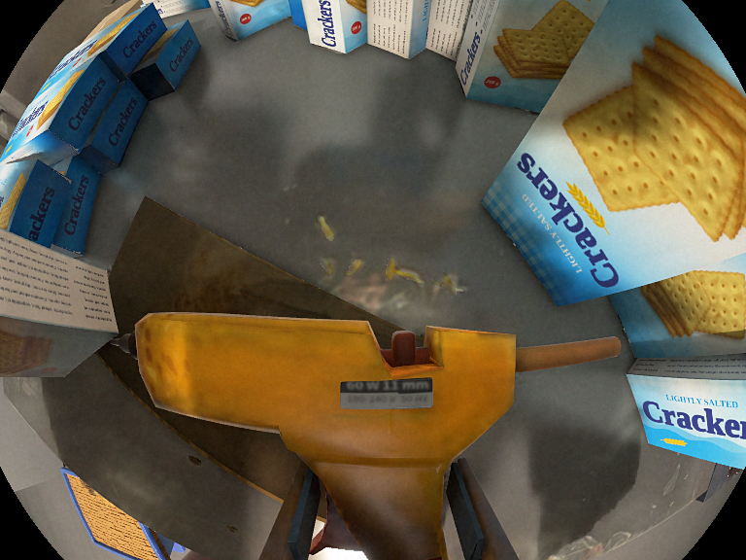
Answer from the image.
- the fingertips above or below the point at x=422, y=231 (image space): below
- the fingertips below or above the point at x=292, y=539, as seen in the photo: above
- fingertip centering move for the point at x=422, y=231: 3.3 centimetres to the right / 11.1 centimetres up
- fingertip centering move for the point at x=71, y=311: 20.6 centimetres to the left / 6.5 centimetres up
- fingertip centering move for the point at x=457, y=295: 5.8 centimetres to the right / 6.4 centimetres up
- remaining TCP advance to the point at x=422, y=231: 12.6 centimetres
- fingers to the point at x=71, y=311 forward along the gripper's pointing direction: 1.8 centimetres
